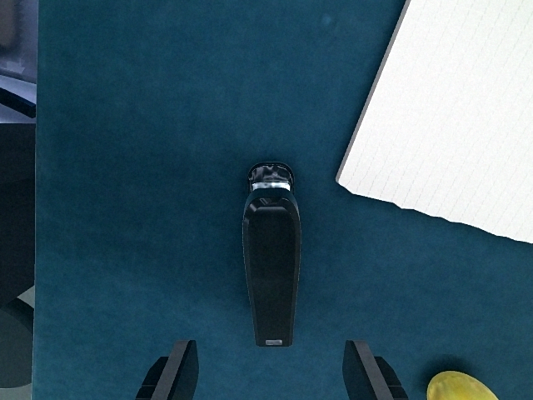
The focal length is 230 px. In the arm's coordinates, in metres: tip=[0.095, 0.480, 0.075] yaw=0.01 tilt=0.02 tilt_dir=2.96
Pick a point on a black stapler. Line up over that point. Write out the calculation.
Black stapler: at (266, 219)
Where the gripper would land: (270, 298)
Error right in the image ≈ -0.002 m
Error up in the image ≈ 0.052 m
Image right, in the arm's axes = (cos(yaw), sin(yaw)) = (cos(0.01), sin(0.01)) = (1.000, 0.010)
Image up, in the arm's axes = (-sin(yaw), cos(yaw)) = (-0.010, 1.000)
Move = error right * image right + error up * image up = -0.002 * (1.000, 0.010) + 0.052 * (-0.010, 1.000) = (-0.003, 0.052) m
Target = tip + move = (0.095, 0.480) + (-0.003, 0.052) = (0.092, 0.532) m
Distance to move = sqrt((-0.003)^2 + 0.052^2) = 0.052 m
Already lined up (within 0.02 m)? 0.052 >= 0.02, so no
